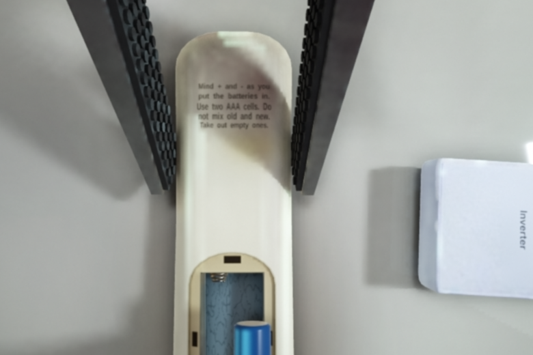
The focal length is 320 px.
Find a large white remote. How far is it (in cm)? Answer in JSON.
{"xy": [475, 217], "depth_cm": 11.3}
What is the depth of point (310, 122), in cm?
9.2
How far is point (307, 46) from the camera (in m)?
0.088
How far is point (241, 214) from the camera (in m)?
0.112
